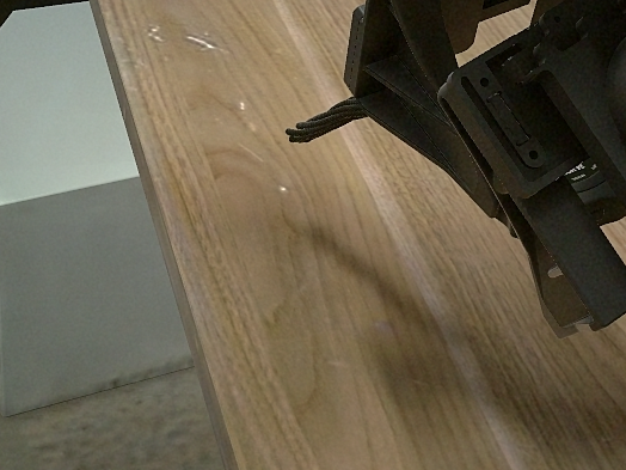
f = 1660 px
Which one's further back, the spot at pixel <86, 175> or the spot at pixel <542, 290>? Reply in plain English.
Given the spot at pixel <86, 175> and the spot at pixel <542, 290>, the farther one from the lens is the spot at pixel <86, 175>.
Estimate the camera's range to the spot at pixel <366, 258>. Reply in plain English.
Along the camera's viewing axis, the spot at pixel <366, 258> is 80 cm out.
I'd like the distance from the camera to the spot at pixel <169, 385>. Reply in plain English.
The range from the camera to the spot at pixel <169, 385> is 213 cm.
